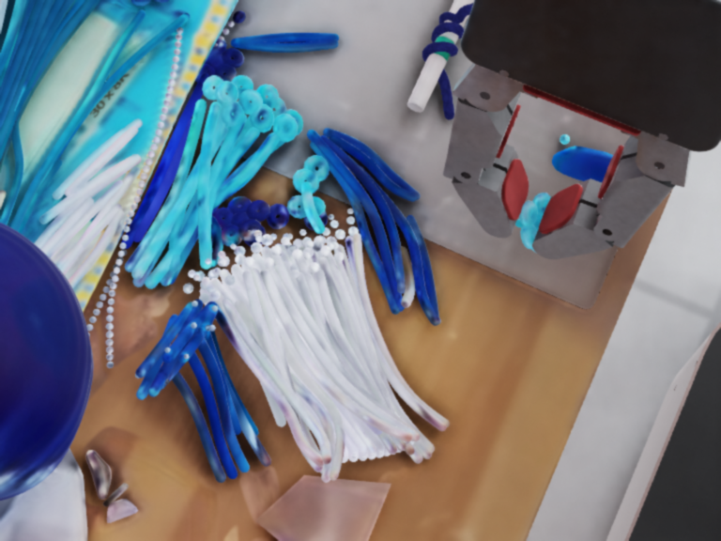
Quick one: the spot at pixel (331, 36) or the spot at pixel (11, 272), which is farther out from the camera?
the spot at pixel (331, 36)

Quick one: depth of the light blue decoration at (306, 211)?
roughly 1.21m

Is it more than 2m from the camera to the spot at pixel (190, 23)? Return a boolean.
false

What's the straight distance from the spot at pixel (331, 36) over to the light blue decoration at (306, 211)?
roughly 0.12m

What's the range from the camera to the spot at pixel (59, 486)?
roughly 1.17m

